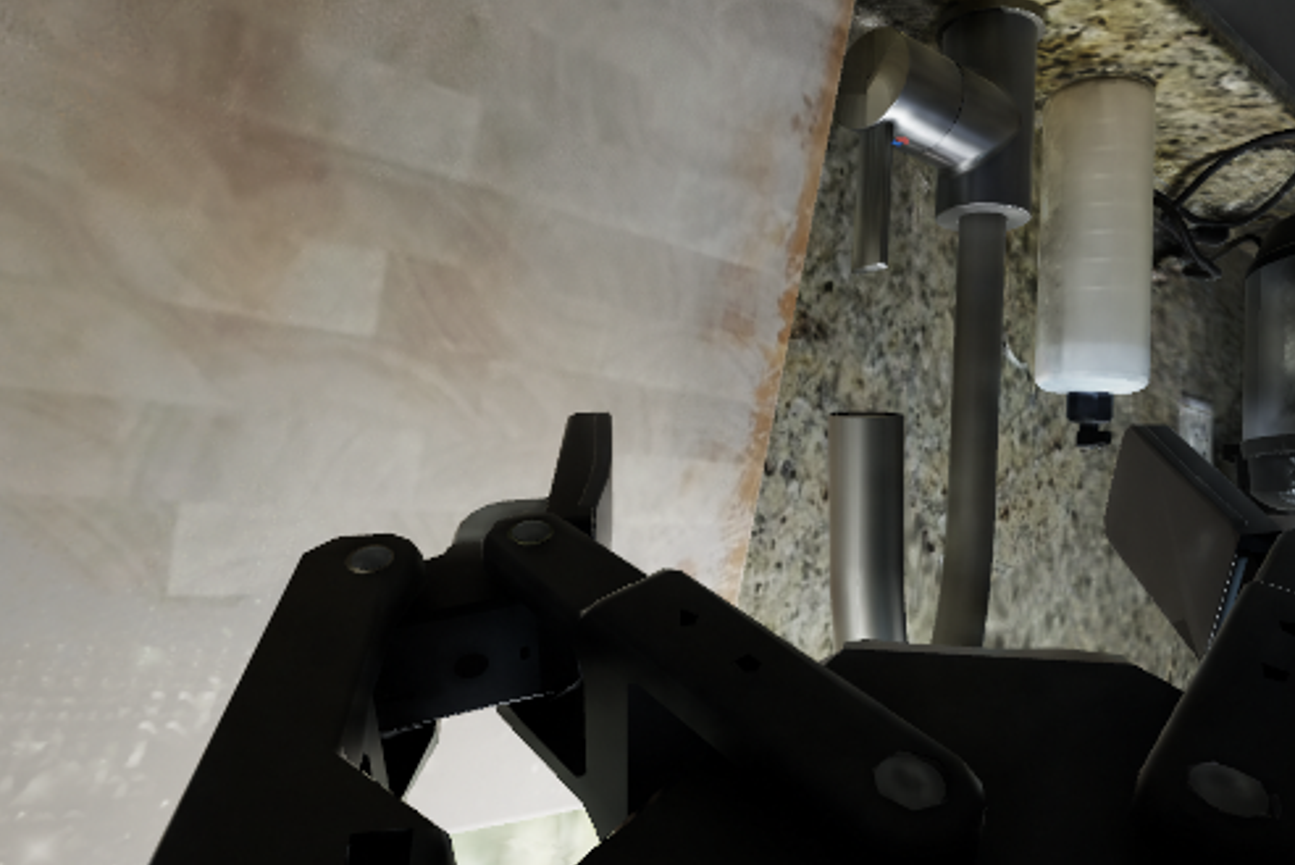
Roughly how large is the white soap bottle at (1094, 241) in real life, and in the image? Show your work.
True span ≈ 17.8 cm
Opposite edges: (1091, 391), (1099, 76)
Apparent span = sqrt((1099 - 1091)^2 + (391 - 76)^2) = 315 px
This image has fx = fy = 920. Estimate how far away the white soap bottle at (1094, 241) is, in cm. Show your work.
Depth = focal length * true span / apparent span = 920 * 17.8 / 315 = 52.0 cm
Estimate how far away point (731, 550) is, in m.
0.38
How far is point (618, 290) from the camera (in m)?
0.32
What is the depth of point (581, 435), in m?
0.14
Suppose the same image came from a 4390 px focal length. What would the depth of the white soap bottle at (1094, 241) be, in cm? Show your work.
Depth = focal length * true span / apparent span = 4390 * 17.8 / 315 = 248.1 cm
